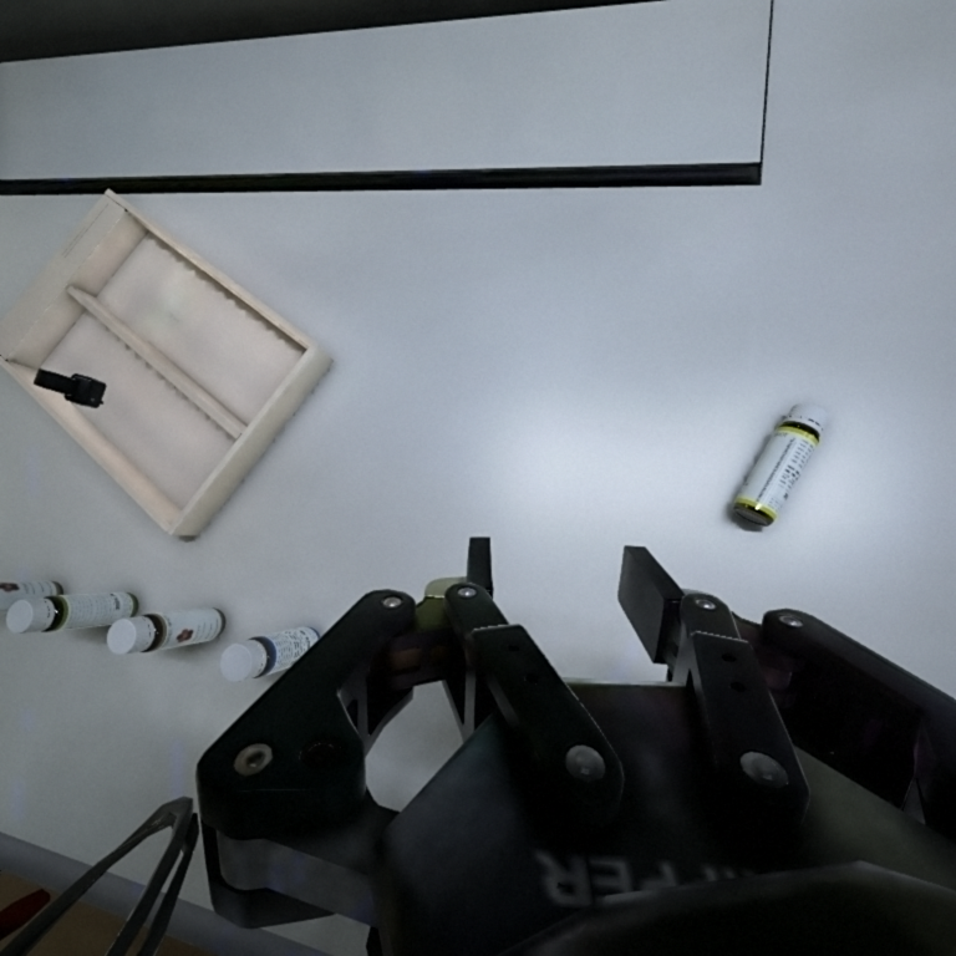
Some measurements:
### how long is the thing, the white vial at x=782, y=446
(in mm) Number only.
66

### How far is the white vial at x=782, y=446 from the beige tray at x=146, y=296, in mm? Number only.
534

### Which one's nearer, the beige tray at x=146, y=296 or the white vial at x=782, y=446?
white vial

